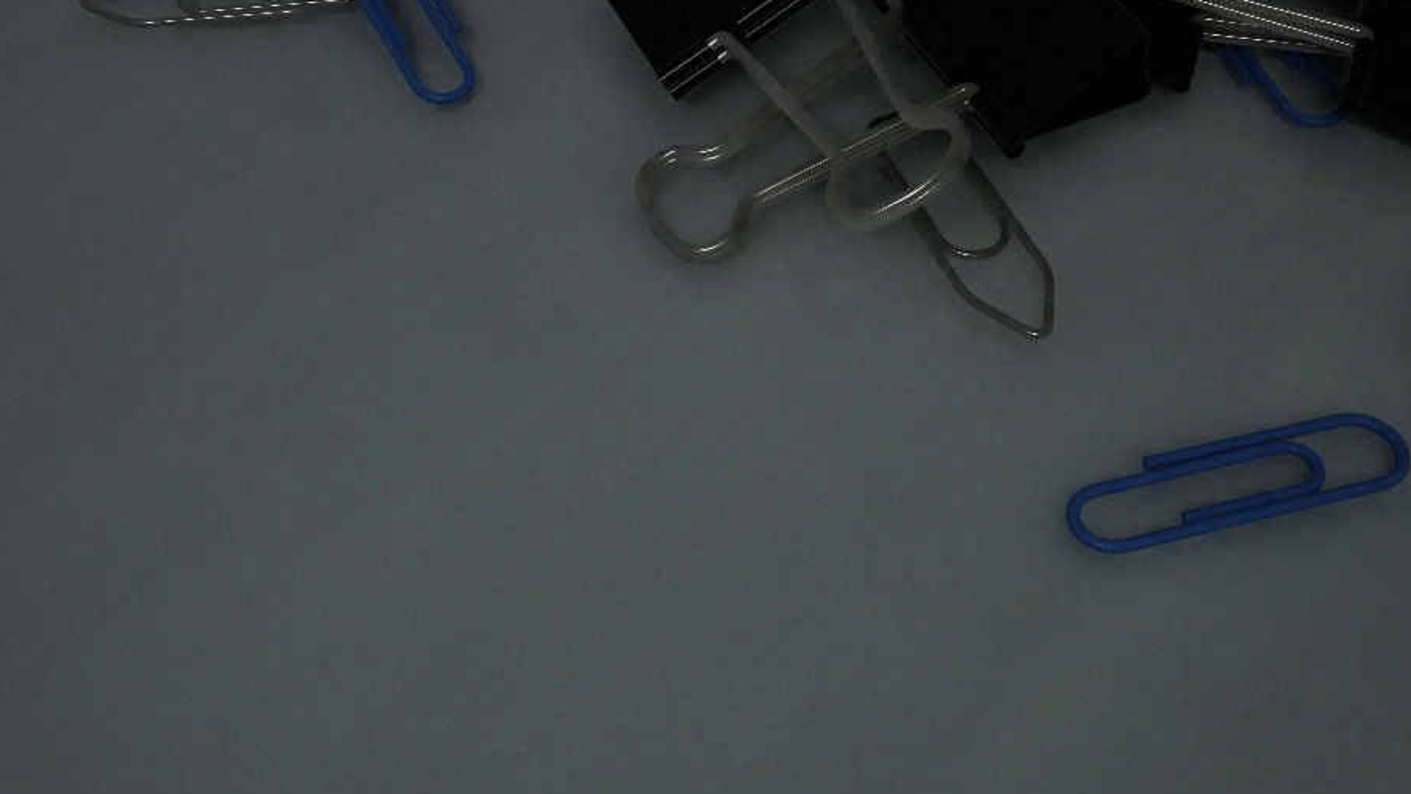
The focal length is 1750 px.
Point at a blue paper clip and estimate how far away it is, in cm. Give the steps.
Position in the image: (1299, 502)
Endpoints: (1067, 521), (1404, 440)
Apparent span = sqrt((1404 - 1067)**2 + (521 - 440)**2) = 347 px
True span ~ 2.8 cm
Depth = focal length * true span / apparent span = 1750 * 2.8 / 347 = 14.1 cm
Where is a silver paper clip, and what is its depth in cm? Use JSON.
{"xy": [976, 182], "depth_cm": 15.7}
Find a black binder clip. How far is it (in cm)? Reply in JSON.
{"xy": [680, 27], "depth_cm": 16.4}
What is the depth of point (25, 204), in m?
0.164
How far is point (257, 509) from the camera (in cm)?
13.9
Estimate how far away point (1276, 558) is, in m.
0.132
